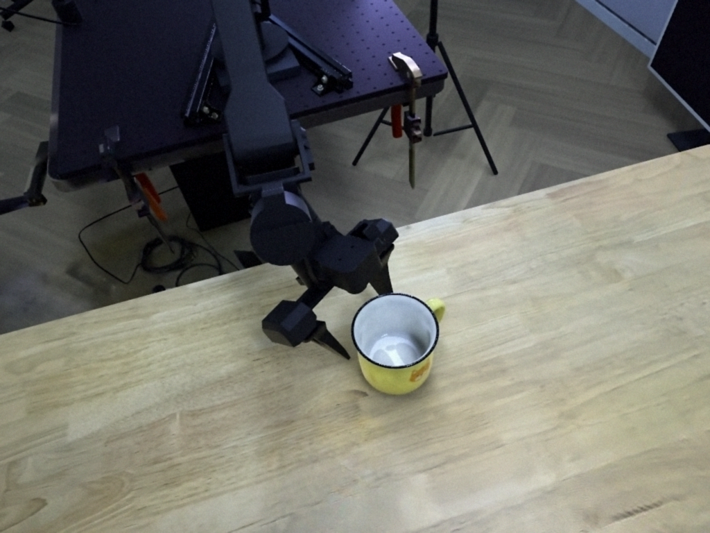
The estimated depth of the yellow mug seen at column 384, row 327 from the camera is 63.2 centimetres.
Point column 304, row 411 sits 60.1 centimetres from the camera.
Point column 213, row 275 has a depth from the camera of 161.8 centimetres.
